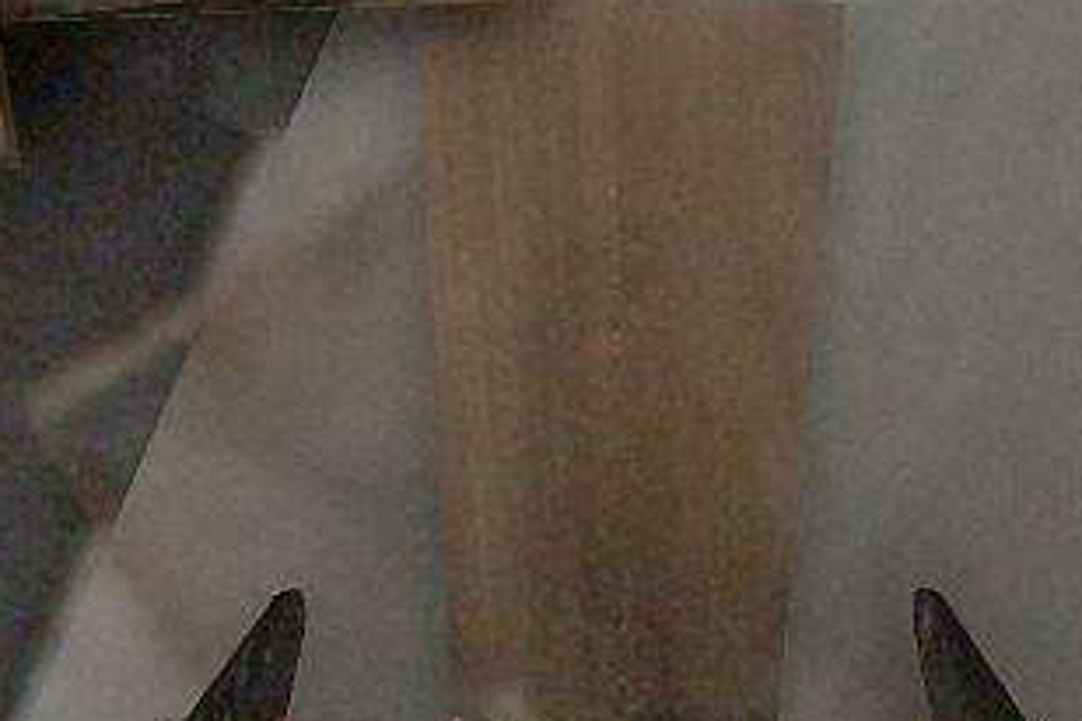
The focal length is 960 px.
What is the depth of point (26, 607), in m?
0.15
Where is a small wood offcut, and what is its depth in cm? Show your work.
Pixel: (635, 365)
Edge pixels: (434, 350), (812, 377)
Apparent size = √((812 - 434)² + (377 - 350)²) = 379 px
Actual size ≈ 5.6 cm
Depth = focal length · actual size / apparent size = 960 · 5.6 / 379 = 14.2 cm
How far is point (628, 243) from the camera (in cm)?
13.8
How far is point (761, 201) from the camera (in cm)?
13.6
